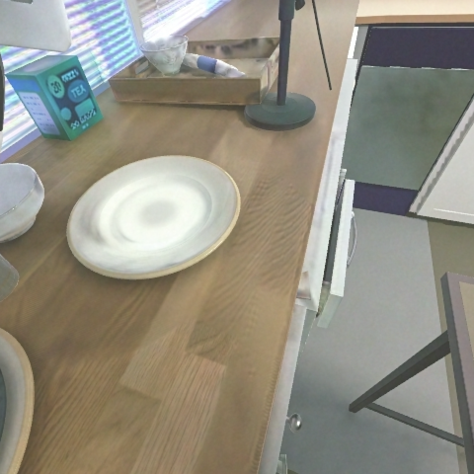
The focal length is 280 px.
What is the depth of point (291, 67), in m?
0.790
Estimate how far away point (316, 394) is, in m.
1.118
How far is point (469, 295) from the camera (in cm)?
46.4
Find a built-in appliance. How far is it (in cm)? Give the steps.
Position in the image: (399, 89)
Opposite edges: (400, 187), (441, 26)
Span in pixels = √((441 - 400)² + (187 - 26)²) = 166 px
Physical span ≈ 72.2 cm
Distance = focal length × physical span / span in pixels = 280 × 72.2 / 166 = 121.8 cm
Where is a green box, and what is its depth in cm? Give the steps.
Position in the image: (59, 101)
Opposite edges: (27, 112), (88, 84)
Span in pixels = √((88 - 27)² + (112 - 84)²) = 67 px
Physical span ≈ 13.9 cm
Distance = focal length × physical span / span in pixels = 280 × 13.9 / 67 = 58.1 cm
